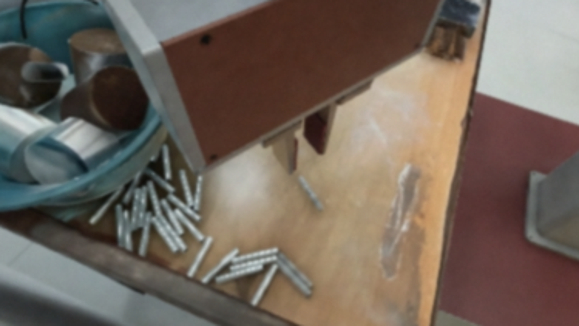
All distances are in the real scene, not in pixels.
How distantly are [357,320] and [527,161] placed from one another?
0.827 m

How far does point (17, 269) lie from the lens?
1097 mm

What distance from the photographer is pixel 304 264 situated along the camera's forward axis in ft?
0.896

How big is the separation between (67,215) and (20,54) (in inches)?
4.55

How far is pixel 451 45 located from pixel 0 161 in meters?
0.369

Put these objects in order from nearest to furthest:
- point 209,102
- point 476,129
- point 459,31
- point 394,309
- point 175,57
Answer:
1. point 175,57
2. point 209,102
3. point 394,309
4. point 459,31
5. point 476,129

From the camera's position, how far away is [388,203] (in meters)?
0.292

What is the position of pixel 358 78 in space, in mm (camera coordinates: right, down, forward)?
(40, -47, 199)

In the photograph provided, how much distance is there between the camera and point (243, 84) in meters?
0.146

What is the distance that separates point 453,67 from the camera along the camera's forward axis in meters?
0.354

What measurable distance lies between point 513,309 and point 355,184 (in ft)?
2.091

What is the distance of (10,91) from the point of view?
0.270 meters

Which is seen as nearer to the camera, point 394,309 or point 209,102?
point 209,102

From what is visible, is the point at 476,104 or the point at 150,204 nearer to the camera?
the point at 150,204

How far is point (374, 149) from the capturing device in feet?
1.028

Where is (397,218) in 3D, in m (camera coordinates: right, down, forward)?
(0.085, 0.041, 0.286)

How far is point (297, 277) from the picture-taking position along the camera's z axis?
0.873 ft
